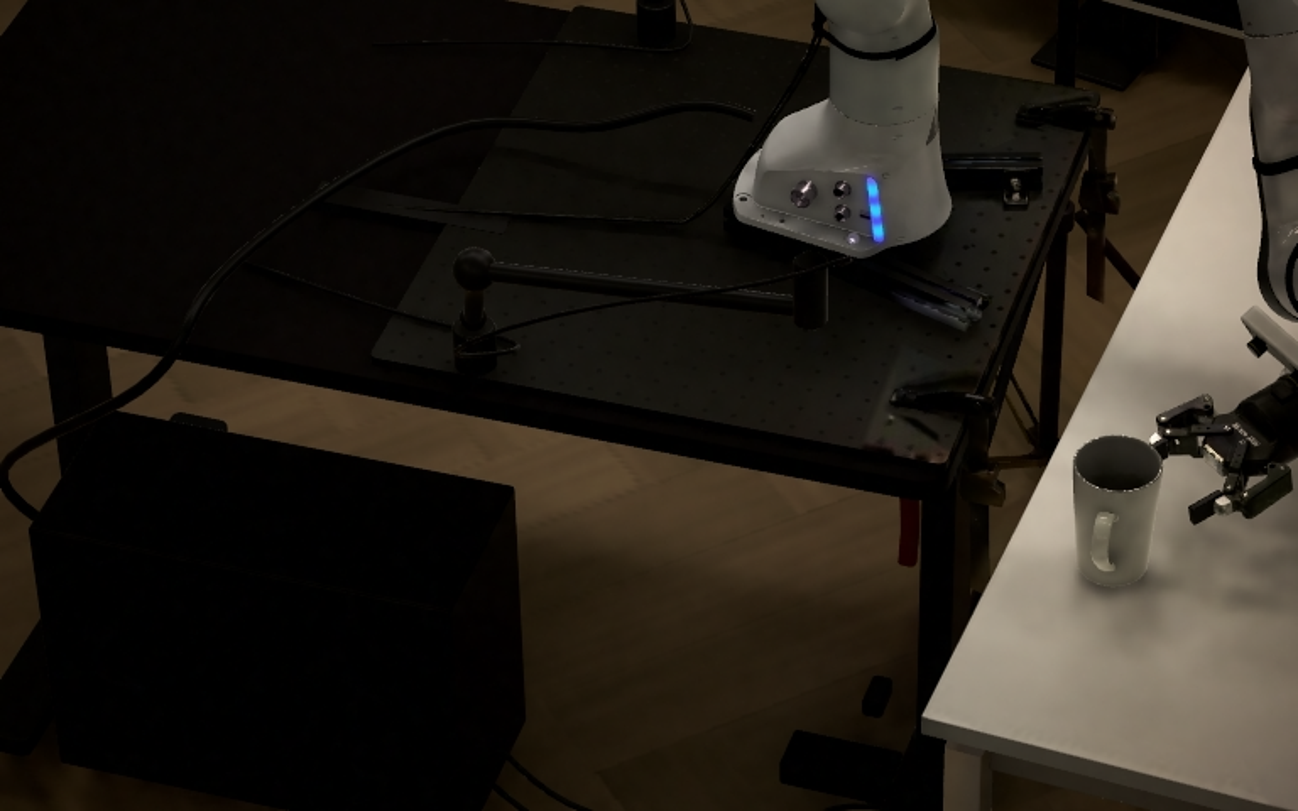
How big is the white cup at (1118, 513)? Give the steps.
Actual span ≈ 14.6 cm
Opposite edges: (1118, 434), (1118, 586)
Apparent span = 586 - 434 = 152 px
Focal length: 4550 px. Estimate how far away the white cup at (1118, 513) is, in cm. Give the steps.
Depth = focal length × actual span / apparent span = 4550 × 14.6 / 152 = 437.0 cm
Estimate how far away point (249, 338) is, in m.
4.624
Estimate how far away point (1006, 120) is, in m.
4.874
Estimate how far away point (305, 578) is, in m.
4.900
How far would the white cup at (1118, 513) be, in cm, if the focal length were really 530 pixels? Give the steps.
Depth = focal length × actual span / apparent span = 530 × 14.6 / 152 = 50.9 cm
